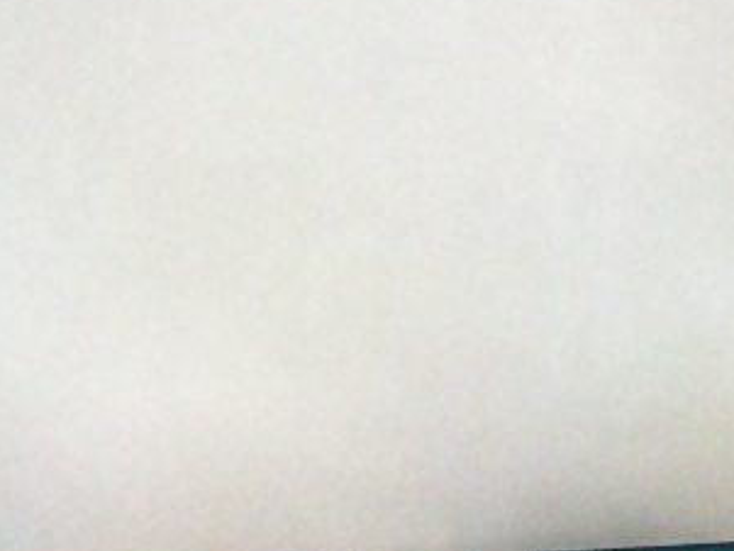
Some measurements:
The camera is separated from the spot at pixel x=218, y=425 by 15 centimetres.
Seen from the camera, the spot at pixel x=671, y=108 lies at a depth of 15 centimetres.
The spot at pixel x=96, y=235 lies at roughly 15 centimetres from the camera.
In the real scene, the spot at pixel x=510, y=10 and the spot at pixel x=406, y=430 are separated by 3 centimetres, point to point.
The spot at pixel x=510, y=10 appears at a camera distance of 15 centimetres.
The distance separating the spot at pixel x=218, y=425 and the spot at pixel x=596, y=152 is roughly 4 centimetres.
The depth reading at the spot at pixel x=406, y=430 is 15 centimetres.
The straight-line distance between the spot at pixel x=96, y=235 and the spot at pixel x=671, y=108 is 4 centimetres.
